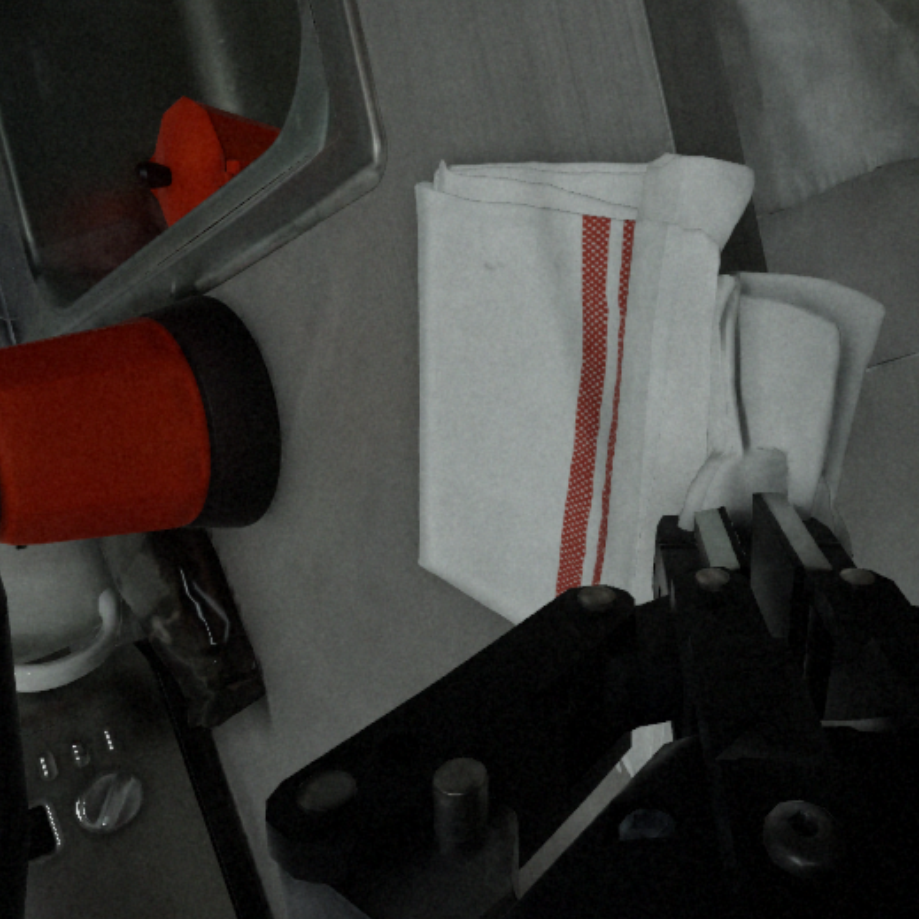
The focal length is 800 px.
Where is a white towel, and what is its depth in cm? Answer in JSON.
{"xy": [555, 420], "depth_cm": 25.1}
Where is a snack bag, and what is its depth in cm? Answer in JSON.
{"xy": [177, 569], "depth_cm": 42.7}
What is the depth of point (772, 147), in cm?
29.4
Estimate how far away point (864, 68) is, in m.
0.371
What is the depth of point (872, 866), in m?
0.065
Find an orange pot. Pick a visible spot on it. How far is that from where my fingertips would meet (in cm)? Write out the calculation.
Where the fingertips would meet: at (728, 535), depth: about 16.9 cm
Orange pot: at (73, 431), depth: about 32.0 cm
Forward = object depth - fingertip depth = 32.0 - 16.9 = 15.1 cm
Right of the fingertips: about -23.4 cm
Down from the fingertips: about -2.5 cm
Total distance = sqrt(forward^2 + right^2 + down^2) = sqrt(15.1^2 + (-23.4)^2 + (-2.5)^2) = 28.0 cm
